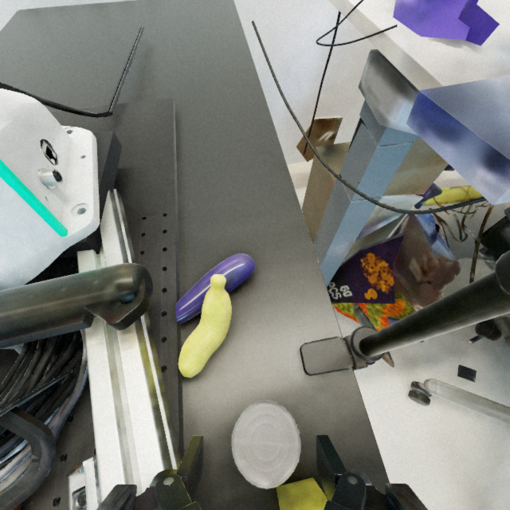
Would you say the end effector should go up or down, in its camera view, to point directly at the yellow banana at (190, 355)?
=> Up, in its own frame.
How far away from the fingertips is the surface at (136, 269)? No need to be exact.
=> The surface at (136, 269) is 6 in away.
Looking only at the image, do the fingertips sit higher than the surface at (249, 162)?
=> No.
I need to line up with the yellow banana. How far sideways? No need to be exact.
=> About 2 in left, I think.
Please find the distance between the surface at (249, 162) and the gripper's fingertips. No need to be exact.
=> I'd put it at 13 in.
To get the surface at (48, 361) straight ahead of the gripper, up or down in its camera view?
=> Go up to aim at the surface at (48, 361).
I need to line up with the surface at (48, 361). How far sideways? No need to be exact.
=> Roughly 7 in left.
